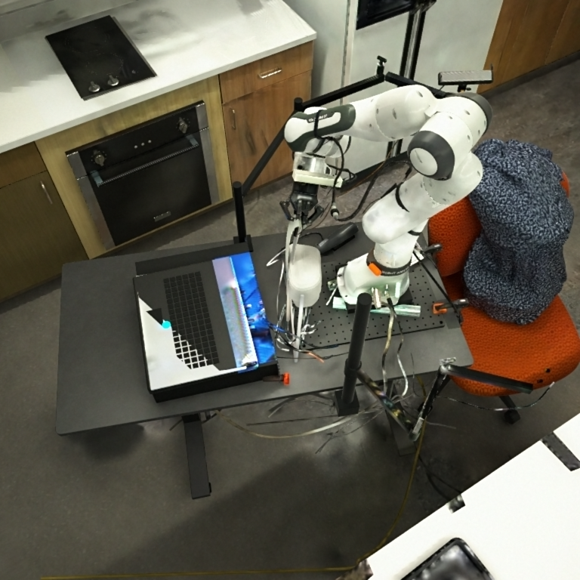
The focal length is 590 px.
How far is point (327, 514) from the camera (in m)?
2.223
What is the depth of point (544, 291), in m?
2.027
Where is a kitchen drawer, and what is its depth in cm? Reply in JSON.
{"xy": [294, 62], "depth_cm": 254.4}
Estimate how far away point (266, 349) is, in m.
1.672
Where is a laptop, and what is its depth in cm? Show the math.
Pixel: (170, 306)
Endpoints: (140, 335), (245, 313)
Size in pixels = sqrt((245 - 140)^2 + (335 - 313)^2) = 107 px
Actual size: about 30.0 cm
Distance from the camera = focal length * actual size / size in pixels = 590 * 30.0 / 107 = 165.4 cm
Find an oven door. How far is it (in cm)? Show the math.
Pixel: (186, 169)
Endpoints: (91, 214), (214, 163)
Size in pixels = sqrt((214 - 91)^2 + (214 - 163)^2) = 133 px
Actual size: about 58.9 cm
Distance from the camera = focal length * actual size / size in pixels = 590 * 58.9 / 133 = 261.3 cm
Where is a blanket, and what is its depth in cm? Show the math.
Pixel: (510, 268)
Endpoints: (511, 322), (526, 142)
Size in pixels = sqrt((526 - 511)^2 + (322 - 142)^2) = 181 px
Actual size: about 61.7 cm
Distance from the camera = focal length * actual size / size in pixels = 590 * 61.7 / 181 = 201.1 cm
